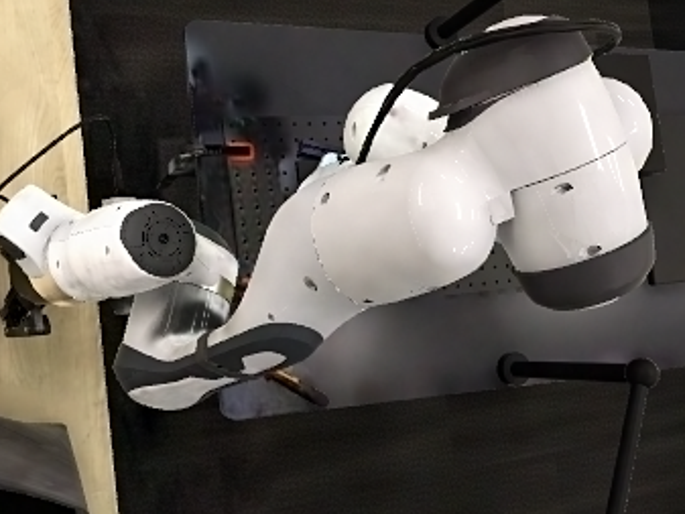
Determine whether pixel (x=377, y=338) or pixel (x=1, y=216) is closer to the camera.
pixel (x=1, y=216)

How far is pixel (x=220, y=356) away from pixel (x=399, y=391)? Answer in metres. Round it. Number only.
0.6

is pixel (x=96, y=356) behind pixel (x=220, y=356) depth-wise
yep

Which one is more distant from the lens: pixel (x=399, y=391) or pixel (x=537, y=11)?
pixel (x=537, y=11)

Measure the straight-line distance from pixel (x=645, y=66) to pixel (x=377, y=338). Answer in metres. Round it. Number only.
0.7

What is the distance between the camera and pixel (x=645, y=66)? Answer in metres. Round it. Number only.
1.4

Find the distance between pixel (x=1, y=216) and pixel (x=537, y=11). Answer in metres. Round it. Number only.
2.0

